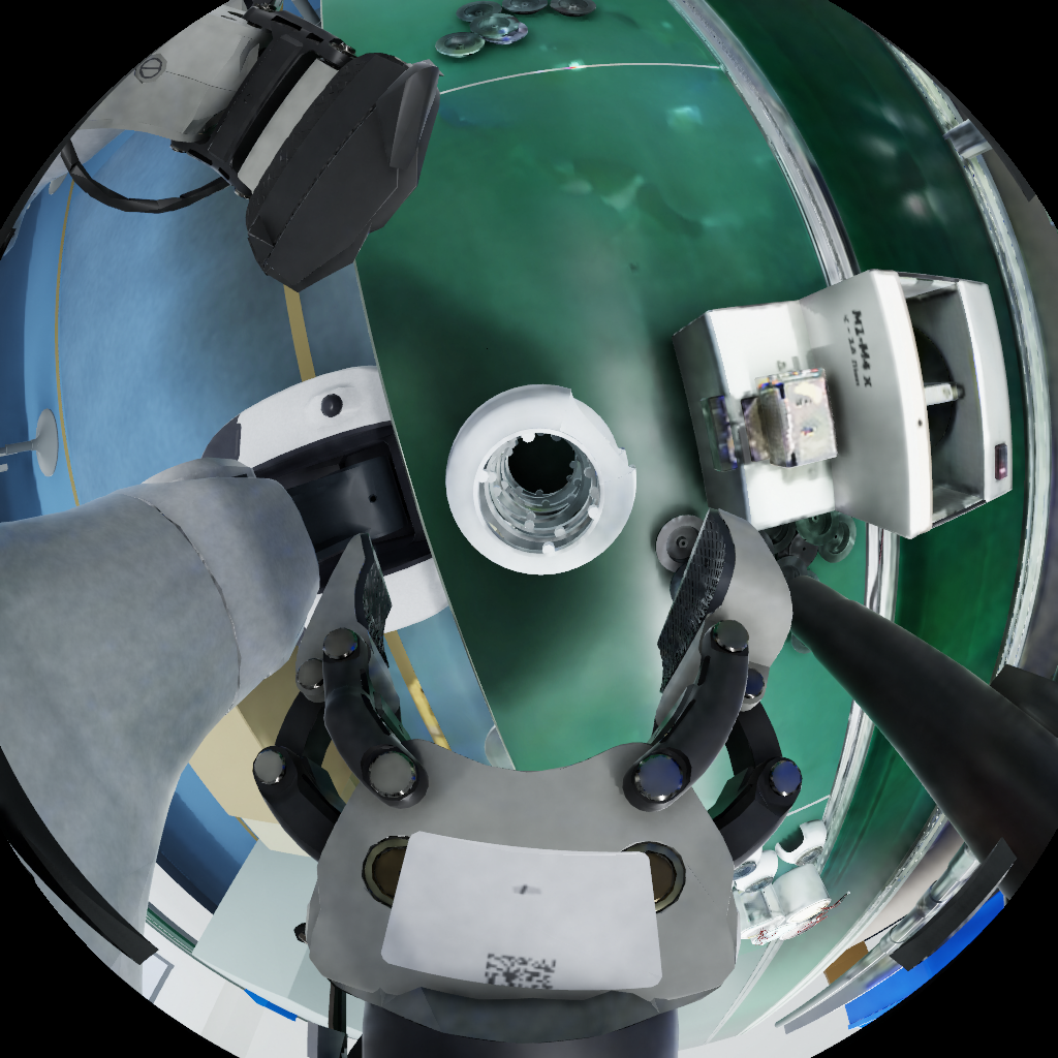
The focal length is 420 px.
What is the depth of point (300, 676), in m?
0.081
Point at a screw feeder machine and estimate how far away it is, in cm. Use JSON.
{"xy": [879, 419], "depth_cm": 14.0}
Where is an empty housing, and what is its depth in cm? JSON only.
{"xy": [551, 408], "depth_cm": 13.5}
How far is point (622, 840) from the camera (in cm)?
5.3
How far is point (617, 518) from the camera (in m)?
0.145
